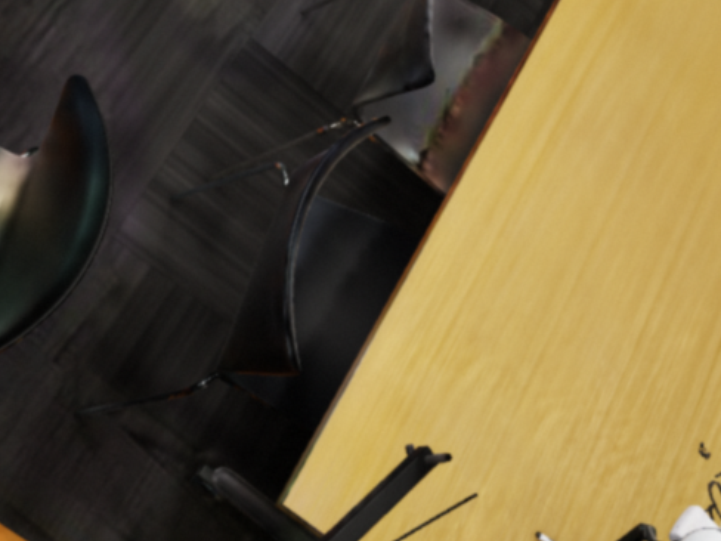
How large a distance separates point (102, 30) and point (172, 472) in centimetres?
97.1

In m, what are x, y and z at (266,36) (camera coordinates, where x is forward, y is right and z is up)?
(2.831, -0.222, 0.554)

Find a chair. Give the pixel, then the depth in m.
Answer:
(309, 291), 2.261 m

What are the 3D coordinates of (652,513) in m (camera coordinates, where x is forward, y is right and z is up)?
(2.078, 0.493, -0.411)

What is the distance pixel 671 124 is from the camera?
7.577ft

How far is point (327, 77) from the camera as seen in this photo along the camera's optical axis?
9.491 ft

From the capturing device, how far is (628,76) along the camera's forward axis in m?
2.28

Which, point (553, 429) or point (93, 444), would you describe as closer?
point (553, 429)

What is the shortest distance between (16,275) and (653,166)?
3.865ft

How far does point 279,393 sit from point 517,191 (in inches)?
21.61

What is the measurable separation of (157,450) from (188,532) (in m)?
0.18

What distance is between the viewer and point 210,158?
269.0 cm

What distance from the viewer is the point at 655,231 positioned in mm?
2227

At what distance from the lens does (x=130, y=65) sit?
2.64 meters

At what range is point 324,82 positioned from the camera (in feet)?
9.47

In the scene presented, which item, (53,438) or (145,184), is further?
(145,184)

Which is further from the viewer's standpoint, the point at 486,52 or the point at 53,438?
the point at 486,52

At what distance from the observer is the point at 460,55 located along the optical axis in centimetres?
254.4
